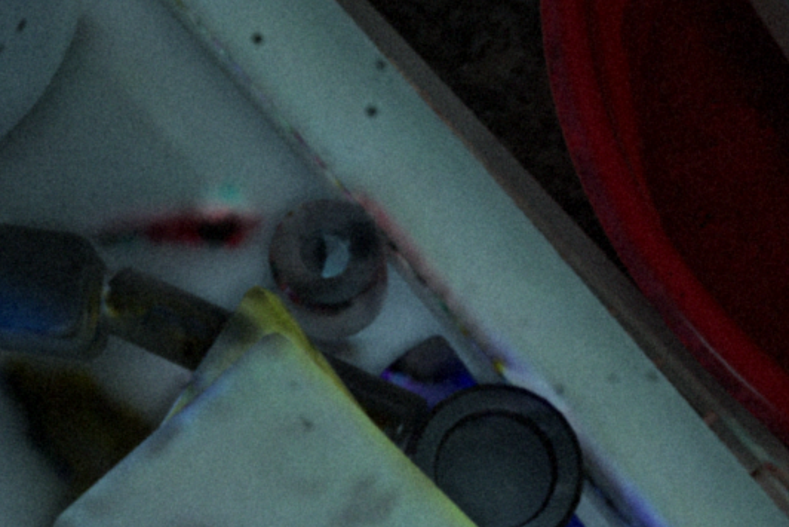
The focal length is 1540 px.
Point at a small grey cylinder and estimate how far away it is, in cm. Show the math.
Position in the image: (335, 259)
Opposite edges: (274, 282), (385, 254)
Span in pixels = √((385 − 274)² + (282 − 254)²) = 114 px
Actual span ≈ 1.5 cm
Depth = focal length × actual span ÷ span in pixels = 1540 × 1.5 ÷ 114 = 20.3 cm
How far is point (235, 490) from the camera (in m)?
0.189
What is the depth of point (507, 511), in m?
0.201
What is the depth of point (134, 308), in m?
0.213
